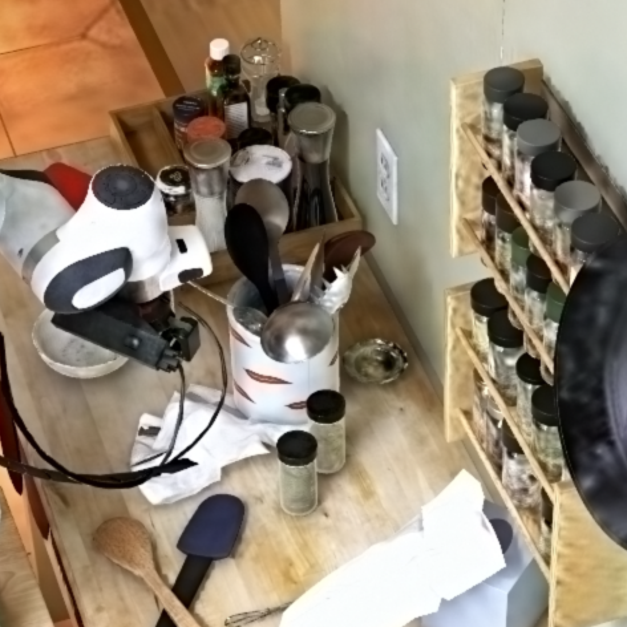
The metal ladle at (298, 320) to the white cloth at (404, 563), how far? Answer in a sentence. Taking depth into account, the metal ladle at (298, 320) and the white cloth at (404, 563) are 1.0 feet apart.
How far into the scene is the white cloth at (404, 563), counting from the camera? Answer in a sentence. The white cloth at (404, 563) appears at a camera distance of 9.0 feet.
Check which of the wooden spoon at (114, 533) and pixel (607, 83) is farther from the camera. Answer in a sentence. Checking the wooden spoon at (114, 533) against pixel (607, 83), the farther from the camera turns out to be the wooden spoon at (114, 533).
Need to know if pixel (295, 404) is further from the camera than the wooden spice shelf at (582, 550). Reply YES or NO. YES.
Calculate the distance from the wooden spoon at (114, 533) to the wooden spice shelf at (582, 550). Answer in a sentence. distance from the wooden spoon at (114, 533) to the wooden spice shelf at (582, 550) is roughly 2.3 feet
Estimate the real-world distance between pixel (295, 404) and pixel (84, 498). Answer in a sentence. The distance from pixel (295, 404) to pixel (84, 498) is 1.0 feet.
